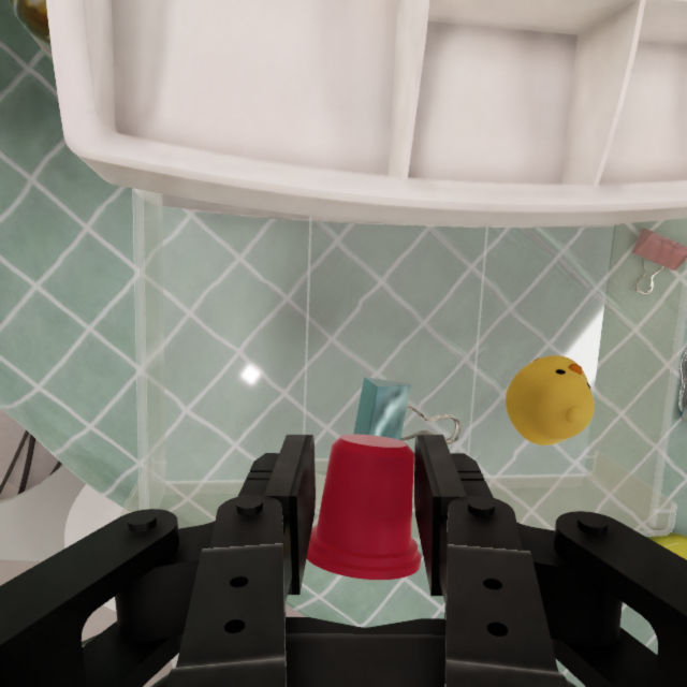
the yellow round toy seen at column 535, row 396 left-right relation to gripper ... right
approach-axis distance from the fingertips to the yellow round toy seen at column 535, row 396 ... 4.1 inches
